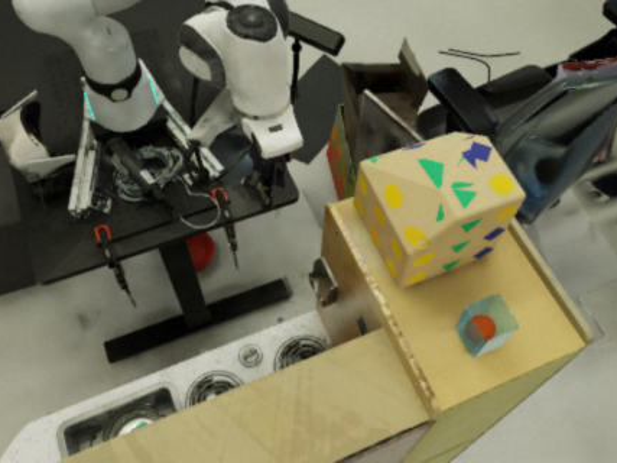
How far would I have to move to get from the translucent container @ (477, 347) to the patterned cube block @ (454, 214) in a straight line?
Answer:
20 cm
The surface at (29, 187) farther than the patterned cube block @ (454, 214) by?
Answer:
54 cm
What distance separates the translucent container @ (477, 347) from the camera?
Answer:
90 cm
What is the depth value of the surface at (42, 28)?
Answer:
115 cm
